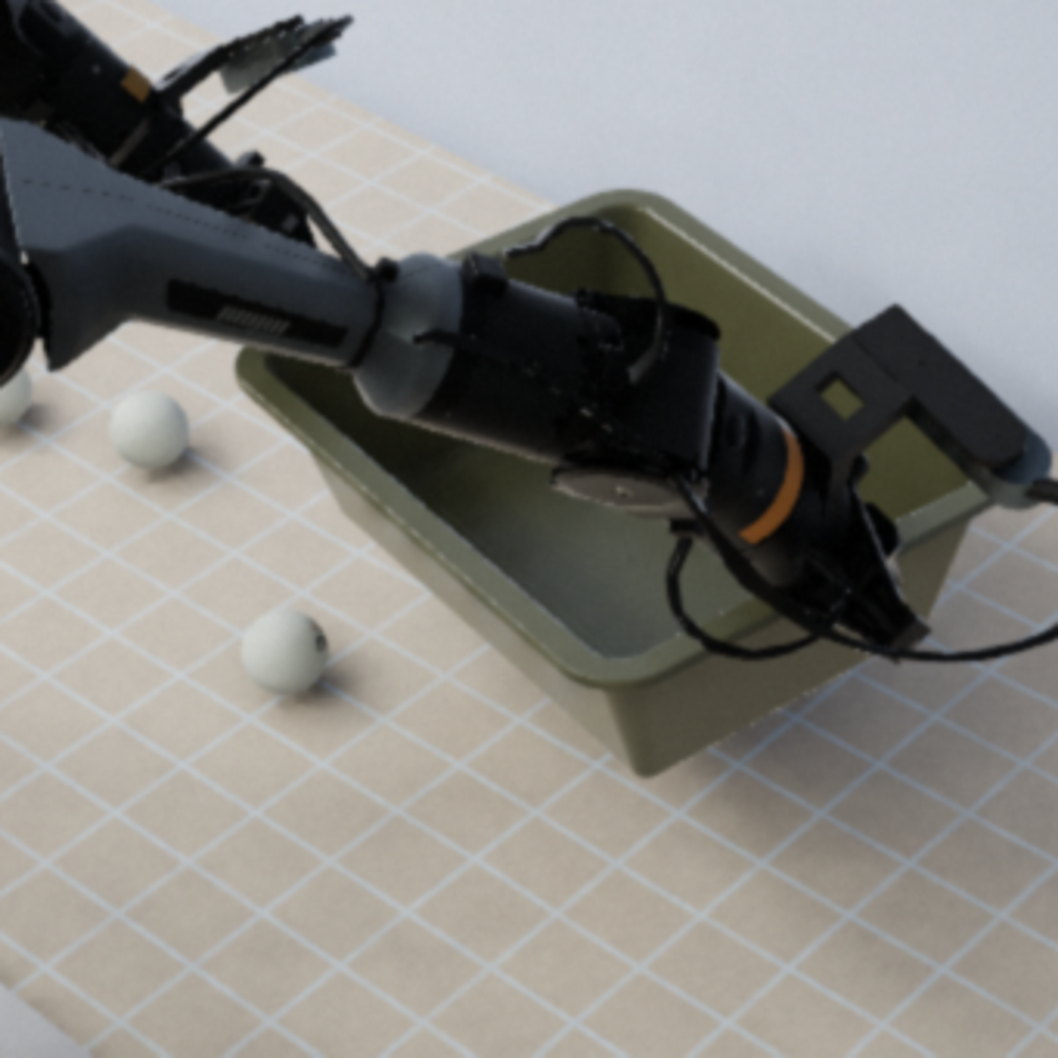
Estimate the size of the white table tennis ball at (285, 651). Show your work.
Physical span ≈ 4.0 cm
Endpoints: (285, 608), (285, 694)
Span in the image = 694 − 608 = 86 px
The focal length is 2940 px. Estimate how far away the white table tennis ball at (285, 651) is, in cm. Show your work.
Distance = focal length × physical span ÷ span in the image = 2940 × 4.0 ÷ 86 = 136.7 cm
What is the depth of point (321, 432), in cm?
128.8
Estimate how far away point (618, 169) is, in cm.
165.6
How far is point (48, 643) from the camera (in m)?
1.410
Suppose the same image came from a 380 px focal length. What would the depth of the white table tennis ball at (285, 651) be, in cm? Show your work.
Distance = focal length × physical span ÷ span in the image = 380 × 4.0 ÷ 86 = 17.7 cm
